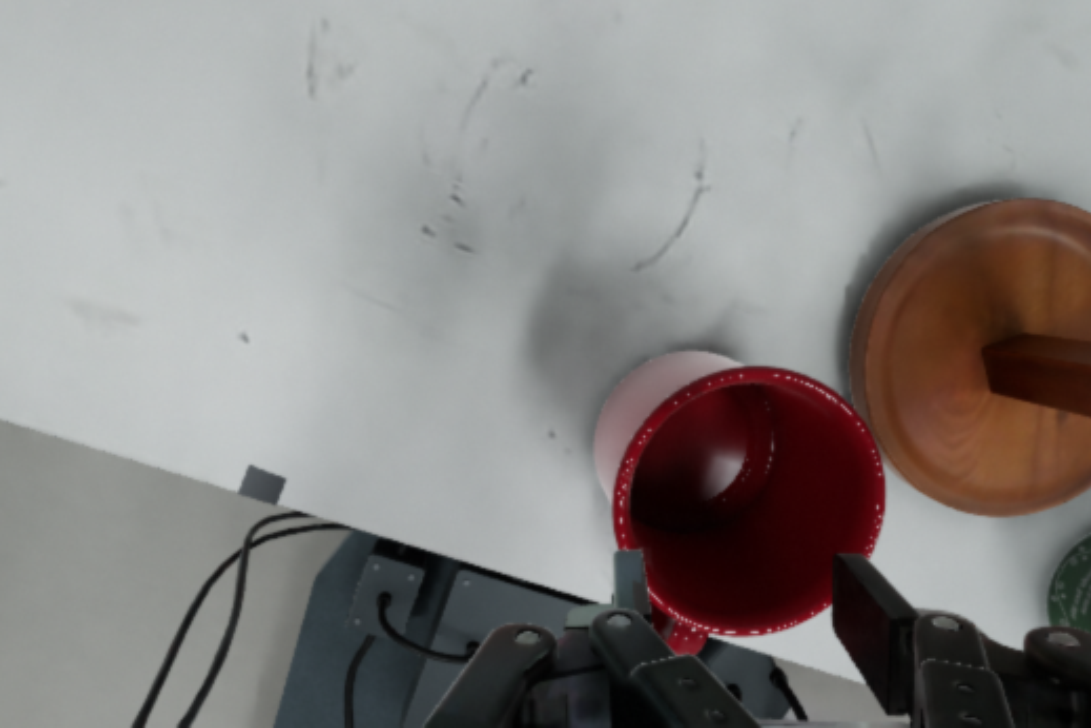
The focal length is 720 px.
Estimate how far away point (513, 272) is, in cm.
32.7
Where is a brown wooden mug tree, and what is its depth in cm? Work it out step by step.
Position in the image: (982, 407)
Edges: (977, 204), (1075, 498)
Apparent span = sqrt((1075 - 977)^2 + (498 - 204)^2) = 310 px
True span: about 14.9 cm
Depth = focal length * true span / apparent span = 720 * 14.9 / 310 = 34.6 cm
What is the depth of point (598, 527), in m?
0.34
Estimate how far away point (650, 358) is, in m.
0.34
